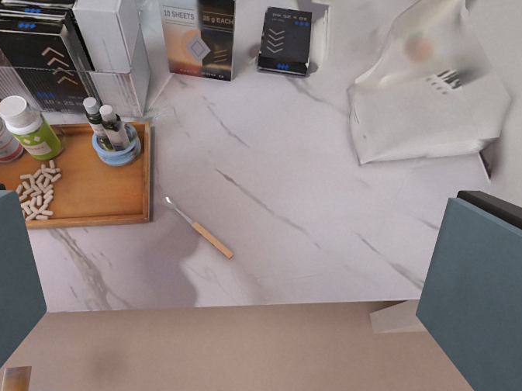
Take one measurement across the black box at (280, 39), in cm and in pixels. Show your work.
Physical size ~ 10.2 cm
Opposite edges: (261, 37), (310, 44)
Apparent size = sqrt((310 - 261)**2 + (44 - 37)**2) = 49 px
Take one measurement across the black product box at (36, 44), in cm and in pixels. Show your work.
Physical size ~ 7.1 cm
Opposite edges: (35, 67), (38, 22)
Apparent size = sqrt((38 - 35)**2 + (67 - 22)**2) = 45 px
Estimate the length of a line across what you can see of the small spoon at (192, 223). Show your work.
Physical size ~ 15.5 cm
Opposite edges: (163, 198), (231, 257)
Apparent size = sqrt((231 - 163)**2 + (257 - 198)**2) = 90 px
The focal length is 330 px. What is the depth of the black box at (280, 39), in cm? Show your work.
Distance from the camera = focal length * physical size / apparent size = 330 * 10.2 / 49 = 68.7 cm
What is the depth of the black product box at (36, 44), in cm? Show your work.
Distance from the camera = focal length * physical size / apparent size = 330 * 7.1 / 45 = 52.1 cm
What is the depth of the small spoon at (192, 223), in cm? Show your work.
Distance from the camera = focal length * physical size / apparent size = 330 * 15.5 / 90 = 56.8 cm
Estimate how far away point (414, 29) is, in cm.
53.8
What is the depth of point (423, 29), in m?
0.535
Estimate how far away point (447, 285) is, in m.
0.064
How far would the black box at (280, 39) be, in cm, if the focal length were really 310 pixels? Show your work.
Distance from the camera = focal length * physical size / apparent size = 310 * 10.2 / 49 = 64.5 cm
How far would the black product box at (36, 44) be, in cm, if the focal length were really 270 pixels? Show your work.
Distance from the camera = focal length * physical size / apparent size = 270 * 7.1 / 45 = 42.6 cm
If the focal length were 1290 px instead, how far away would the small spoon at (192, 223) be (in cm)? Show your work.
Distance from the camera = focal length * physical size / apparent size = 1290 * 15.5 / 90 = 222.2 cm
